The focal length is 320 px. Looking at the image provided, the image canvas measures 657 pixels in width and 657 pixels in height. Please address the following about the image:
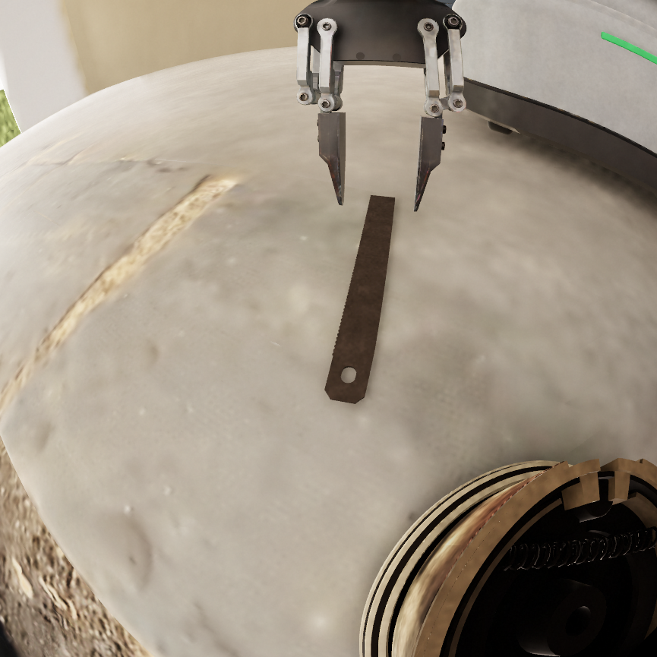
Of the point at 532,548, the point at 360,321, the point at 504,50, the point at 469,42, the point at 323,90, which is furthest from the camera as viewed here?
the point at 469,42

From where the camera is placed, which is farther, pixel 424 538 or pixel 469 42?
pixel 469 42

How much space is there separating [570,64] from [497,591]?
46.9 centimetres

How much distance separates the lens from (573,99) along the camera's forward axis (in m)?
0.24

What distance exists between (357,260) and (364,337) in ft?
0.24

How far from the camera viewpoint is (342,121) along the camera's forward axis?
6.39 inches

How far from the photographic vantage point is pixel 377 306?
21.6 cm

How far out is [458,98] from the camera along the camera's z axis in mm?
130

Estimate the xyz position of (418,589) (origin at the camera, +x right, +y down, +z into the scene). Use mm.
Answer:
(31, 88, 81)

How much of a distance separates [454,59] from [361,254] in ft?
0.52

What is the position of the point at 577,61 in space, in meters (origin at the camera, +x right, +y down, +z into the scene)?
(0.297, -0.297, 0.201)

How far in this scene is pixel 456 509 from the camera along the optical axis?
0.11 metres

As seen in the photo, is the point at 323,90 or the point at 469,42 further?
the point at 469,42

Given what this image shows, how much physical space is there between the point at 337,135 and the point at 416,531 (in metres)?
0.20

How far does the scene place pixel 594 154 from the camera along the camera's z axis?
0.27m

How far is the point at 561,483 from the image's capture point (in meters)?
0.08

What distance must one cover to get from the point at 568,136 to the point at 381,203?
0.28 m

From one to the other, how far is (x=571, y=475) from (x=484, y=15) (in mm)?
474

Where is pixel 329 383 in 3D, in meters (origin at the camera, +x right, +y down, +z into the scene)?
(0.001, 0.032, 0.183)

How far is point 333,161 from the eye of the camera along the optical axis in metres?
0.17

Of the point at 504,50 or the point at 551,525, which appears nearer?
the point at 551,525

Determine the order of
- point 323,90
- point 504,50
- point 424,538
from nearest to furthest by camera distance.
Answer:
point 424,538
point 323,90
point 504,50

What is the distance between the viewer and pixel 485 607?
6.9 centimetres
